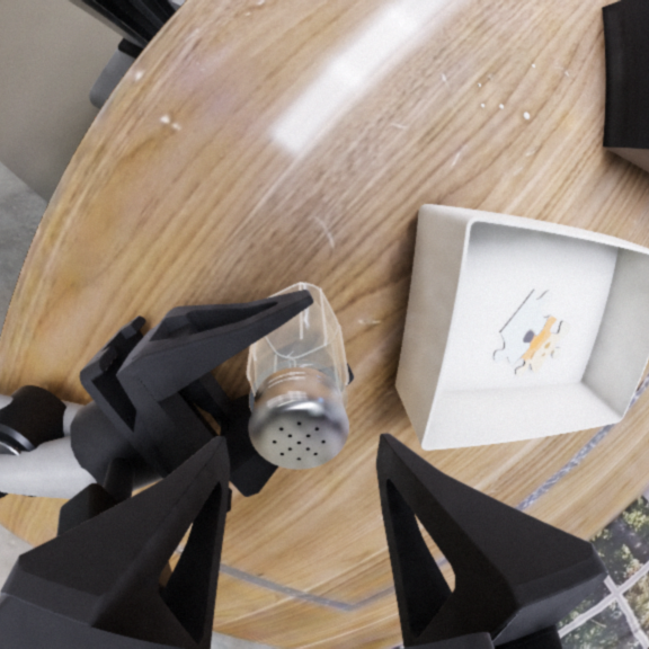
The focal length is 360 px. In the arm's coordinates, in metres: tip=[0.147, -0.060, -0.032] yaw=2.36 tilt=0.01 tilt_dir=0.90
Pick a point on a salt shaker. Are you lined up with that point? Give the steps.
Salt shaker: at (312, 338)
Where the gripper would land: (303, 443)
Gap right in the image ~ 0.004 m
Gap up in the image ~ 0.020 m
Image right, in the arm's axes = (cos(yaw), sin(yaw)) = (cos(2.36), sin(2.36)) = (-0.710, 0.704)
Image up, in the arm's axes = (-sin(yaw), cos(yaw)) = (-0.704, -0.710)
Move = gap right * image right + gap up * image up = 0.004 * (-0.710, 0.704) + 0.020 * (-0.704, -0.710) = (-0.017, -0.011) m
Goal = tip + move = (0.147, -0.060) + (-0.017, -0.011) = (0.130, -0.071) m
Length of the move = sqrt((-0.017)**2 + (-0.011)**2) = 0.02025 m
Lined up (within 0.02 m)? 0.02025 >= 0.02, so no
